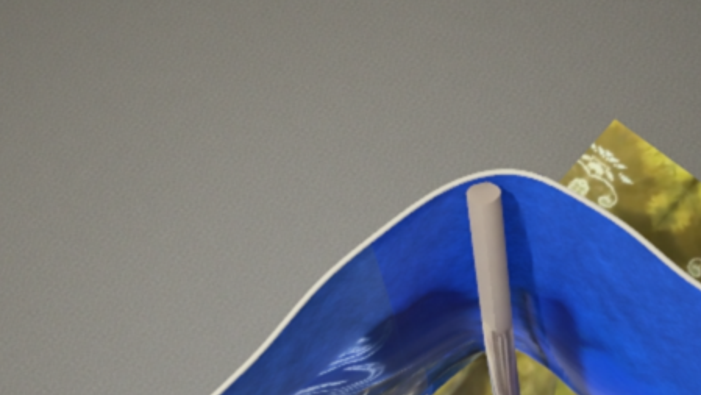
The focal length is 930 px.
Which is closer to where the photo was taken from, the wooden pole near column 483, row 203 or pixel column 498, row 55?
the wooden pole near column 483, row 203

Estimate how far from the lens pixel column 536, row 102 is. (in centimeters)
about 171 cm

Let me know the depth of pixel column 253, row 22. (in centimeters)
about 188 cm

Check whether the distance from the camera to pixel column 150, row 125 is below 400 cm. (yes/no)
yes

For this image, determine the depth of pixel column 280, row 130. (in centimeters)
about 179 cm

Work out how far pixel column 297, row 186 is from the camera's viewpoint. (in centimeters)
about 174 cm

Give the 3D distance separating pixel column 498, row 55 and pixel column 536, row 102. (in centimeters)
about 12 cm

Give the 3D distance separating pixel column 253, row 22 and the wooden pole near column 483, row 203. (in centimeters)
about 107 cm

